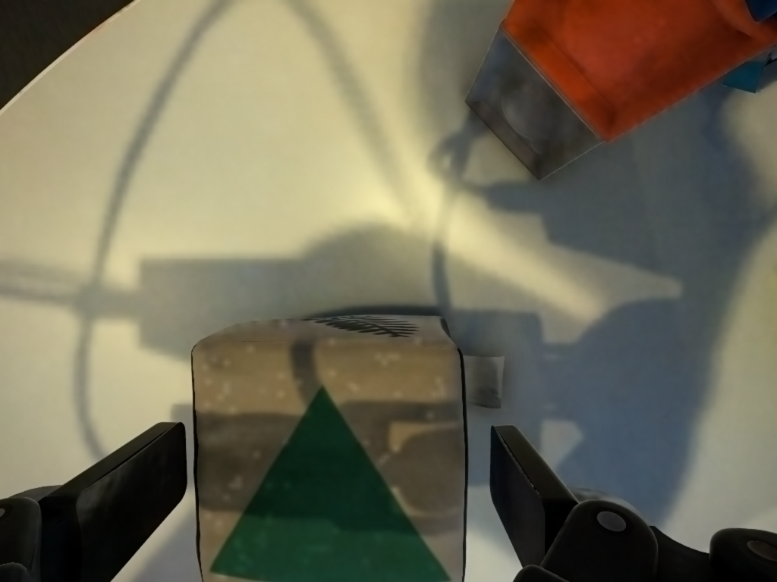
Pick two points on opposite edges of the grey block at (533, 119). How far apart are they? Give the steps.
Physical size ≈ 5.3 cm
Opposite edges: (483, 59), (569, 162)
Size in the image = √((569 − 483)² + (162 − 59)²) = 134 px
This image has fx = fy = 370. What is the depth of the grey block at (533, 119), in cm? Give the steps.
Depth = focal length × physical size / size in the image = 370 × 5.3 / 134 = 14.6 cm
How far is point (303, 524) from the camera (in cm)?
10.1
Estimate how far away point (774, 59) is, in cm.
16.4
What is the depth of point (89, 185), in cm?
17.7
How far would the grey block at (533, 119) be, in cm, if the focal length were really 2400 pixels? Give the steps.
Depth = focal length × physical size / size in the image = 2400 × 5.3 / 134 = 94.9 cm
